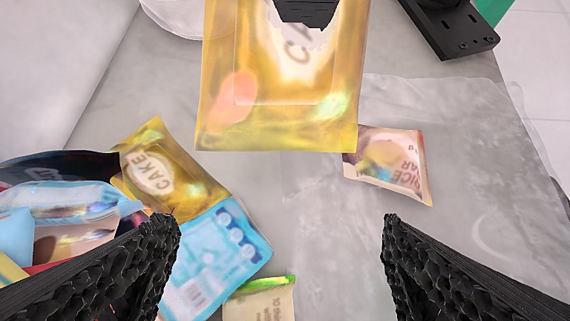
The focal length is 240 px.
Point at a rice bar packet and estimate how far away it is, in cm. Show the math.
Position in the image: (383, 156)
Edges: (384, 187), (404, 130)
Apparent size = √((404 − 384)² + (187 − 130)²) = 60 px
Physical size ≈ 6.0 cm
Distance from the camera = focal length × physical size ÷ apparent size = 240 × 6.0 ÷ 60 = 24.0 cm
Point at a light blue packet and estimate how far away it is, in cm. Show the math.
Position in the image: (75, 198)
Edges: (73, 180), (73, 224)
Apparent size = 224 − 180 = 44 px
Physical size ≈ 3.0 cm
Distance from the camera = focal length × physical size ÷ apparent size = 240 × 3.0 ÷ 44 = 16.4 cm
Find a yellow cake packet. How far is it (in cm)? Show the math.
Position in the image: (242, 98)
Edges: (201, 74), (362, 76)
Apparent size = √((362 − 201)² + (76 − 74)²) = 161 px
Physical size ≈ 6.7 cm
Distance from the camera = focal length × physical size ÷ apparent size = 240 × 6.7 ÷ 161 = 10.0 cm
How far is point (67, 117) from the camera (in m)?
0.248
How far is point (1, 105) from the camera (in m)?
0.192
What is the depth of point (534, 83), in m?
0.978
